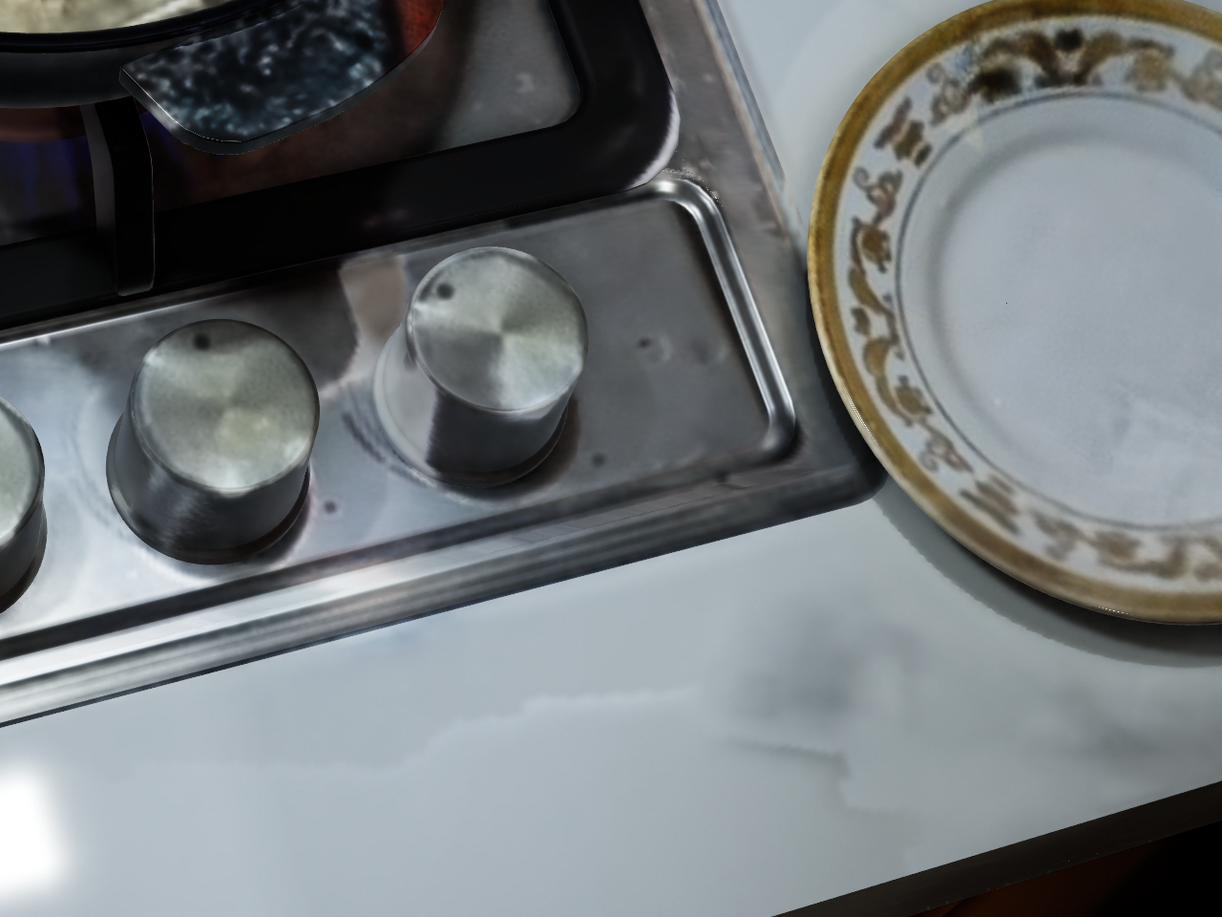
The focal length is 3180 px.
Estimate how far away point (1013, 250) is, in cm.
72.4
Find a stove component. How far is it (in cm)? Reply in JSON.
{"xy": [155, 255], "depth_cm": 67.4}
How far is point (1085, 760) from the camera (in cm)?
68.5
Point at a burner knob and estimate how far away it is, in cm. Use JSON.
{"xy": [196, 486], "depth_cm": 62.4}
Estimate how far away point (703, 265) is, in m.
0.71
